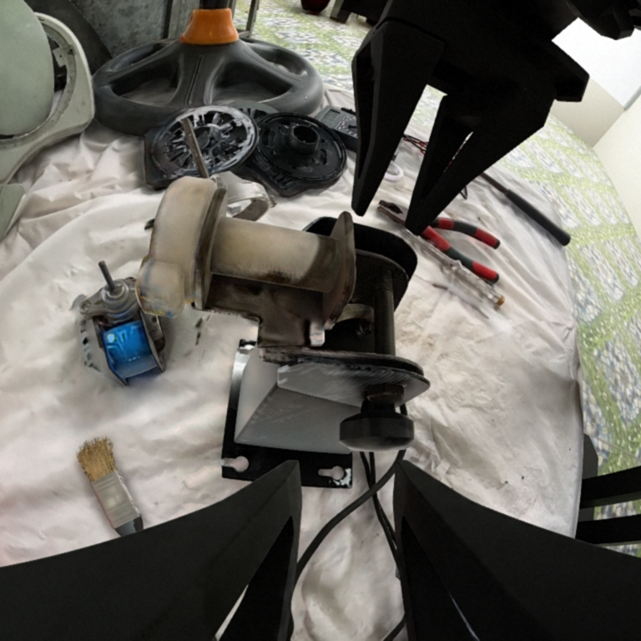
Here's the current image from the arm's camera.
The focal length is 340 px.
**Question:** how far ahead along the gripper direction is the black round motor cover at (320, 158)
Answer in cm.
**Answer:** 34.0 cm

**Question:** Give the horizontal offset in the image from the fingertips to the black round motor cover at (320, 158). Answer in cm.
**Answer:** 3.4 cm left

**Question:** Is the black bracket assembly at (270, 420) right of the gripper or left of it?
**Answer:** left

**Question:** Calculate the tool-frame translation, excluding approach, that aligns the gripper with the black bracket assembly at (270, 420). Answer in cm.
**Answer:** 4.1 cm left and 2.9 cm down

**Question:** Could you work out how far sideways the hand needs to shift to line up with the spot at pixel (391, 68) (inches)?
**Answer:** 0.6 in right

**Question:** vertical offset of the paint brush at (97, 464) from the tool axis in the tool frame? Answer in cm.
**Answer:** 7.6 cm down

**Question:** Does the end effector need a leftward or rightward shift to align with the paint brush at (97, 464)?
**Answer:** left

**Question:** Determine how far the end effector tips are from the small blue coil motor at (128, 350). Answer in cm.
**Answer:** 18.9 cm

